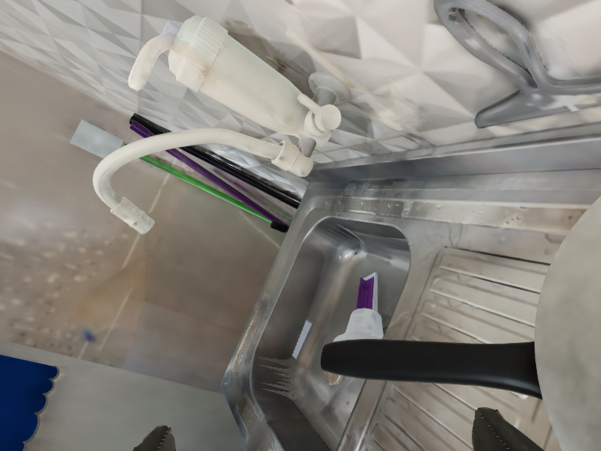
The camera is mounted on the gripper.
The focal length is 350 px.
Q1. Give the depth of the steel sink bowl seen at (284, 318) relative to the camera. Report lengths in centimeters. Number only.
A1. 78.2

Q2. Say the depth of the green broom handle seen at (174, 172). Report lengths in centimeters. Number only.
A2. 106.9

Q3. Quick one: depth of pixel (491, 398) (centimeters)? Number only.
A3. 32.7

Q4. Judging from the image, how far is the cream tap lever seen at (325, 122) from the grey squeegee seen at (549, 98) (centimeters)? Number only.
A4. 18.9

